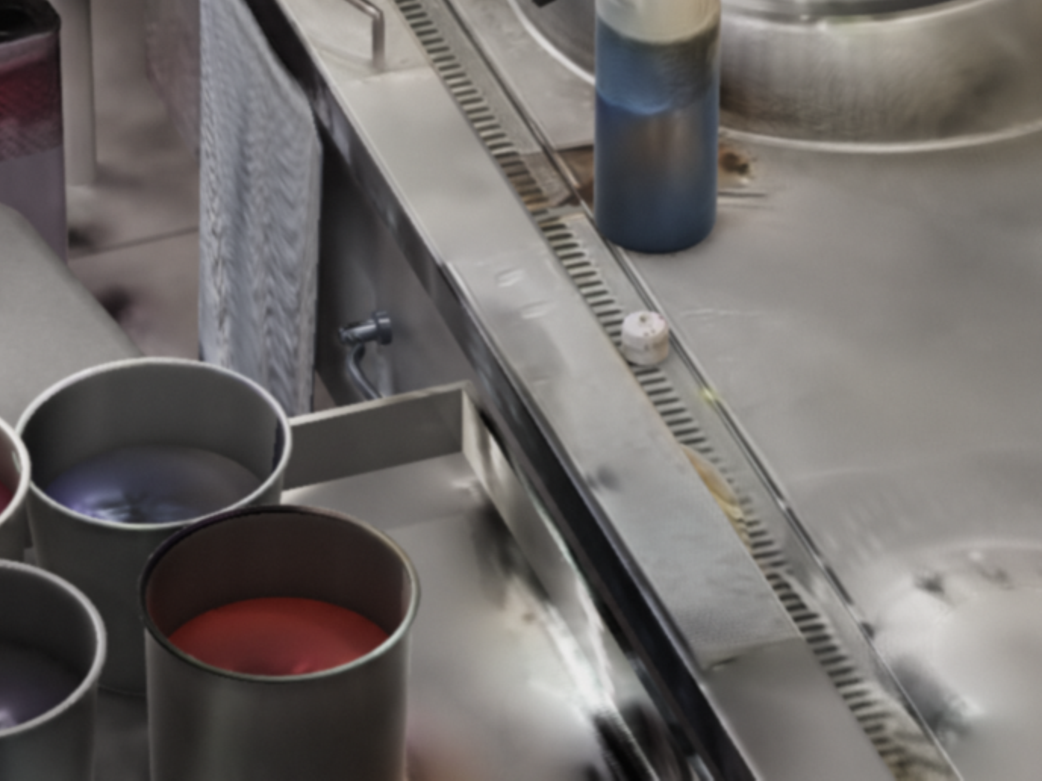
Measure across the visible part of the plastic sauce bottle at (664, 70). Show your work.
True size ≈ 8.6 cm
Opposite edges: (595, 69), (719, 71)
Apparent size = √((719 − 595)² + (71 − 69)²) = 124 px
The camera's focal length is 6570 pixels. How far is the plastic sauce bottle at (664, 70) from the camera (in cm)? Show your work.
Distance from the camera = focal length × true size / apparent size = 6570 × 8.6 / 124 = 455.7 cm
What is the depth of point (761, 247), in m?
4.640
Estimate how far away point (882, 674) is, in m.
4.250
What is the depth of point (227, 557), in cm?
414.3
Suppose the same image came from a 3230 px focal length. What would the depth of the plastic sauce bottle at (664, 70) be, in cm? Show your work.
Distance from the camera = focal length × true size / apparent size = 3230 × 8.6 / 124 = 224.0 cm
